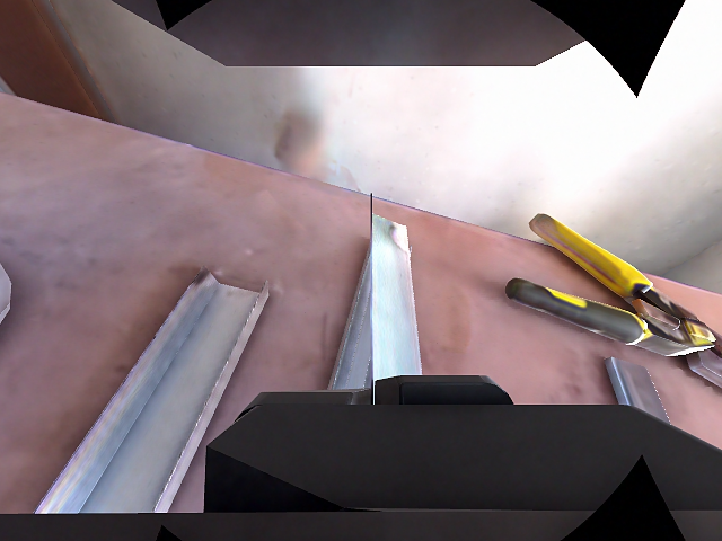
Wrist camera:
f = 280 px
Euclidean the short metal channel seen at 386,333–pixel 186,126: 123.3 centimeters
farther target (pixel 186,126, the short metal channel seen at 386,333): pixel 186,126
the long silver channel seen at 163,437 camera range: 16.3 centimeters
distance the long silver channel seen at 163,437 to pixel 431,369: 17.1 centimeters
pixel 163,352 range from camera: 18.0 centimeters
pixel 431,369 depth from viewpoint: 20.7 centimeters
